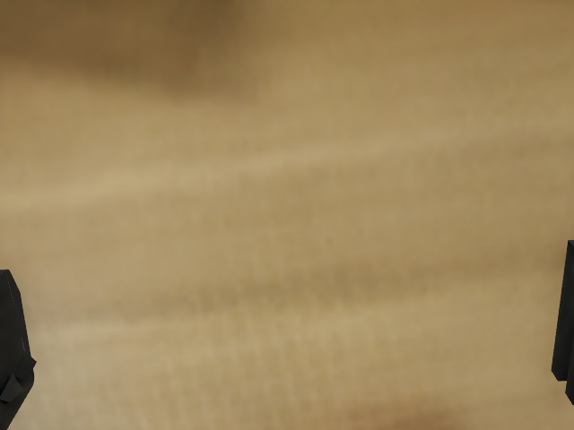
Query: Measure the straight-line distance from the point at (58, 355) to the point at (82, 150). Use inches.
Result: 1.4 inches.
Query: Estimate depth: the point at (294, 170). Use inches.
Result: 4.0 inches.
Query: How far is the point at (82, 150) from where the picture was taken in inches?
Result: 3.9 inches.
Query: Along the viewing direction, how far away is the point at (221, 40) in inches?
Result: 3.7 inches.
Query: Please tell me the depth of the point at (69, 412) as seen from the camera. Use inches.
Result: 4.5 inches.
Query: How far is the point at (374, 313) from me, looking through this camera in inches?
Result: 4.3 inches.
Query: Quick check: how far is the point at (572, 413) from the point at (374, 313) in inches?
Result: 1.6 inches.
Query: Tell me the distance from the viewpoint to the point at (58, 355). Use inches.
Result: 4.3 inches.
